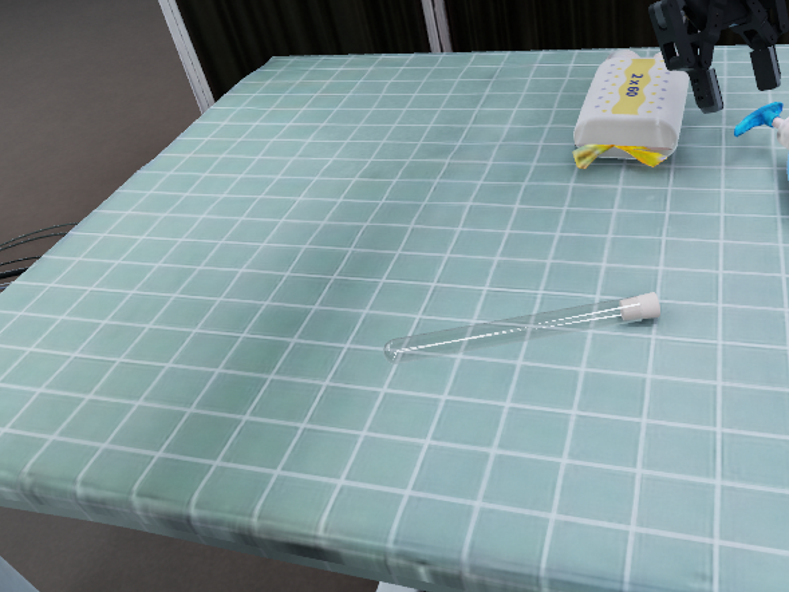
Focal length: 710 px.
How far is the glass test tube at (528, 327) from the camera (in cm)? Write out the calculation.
Actual size ≈ 19.6 cm
Edge pixels: (383, 353), (641, 307)
Size in the image = sqrt((641 - 383)^2 + (353 - 307)^2) = 262 px
Depth = focal length * actual size / size in the image = 710 * 19.6 / 262 = 53.1 cm
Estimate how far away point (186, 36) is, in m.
0.984
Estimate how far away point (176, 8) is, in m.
0.961
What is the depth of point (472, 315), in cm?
57.4
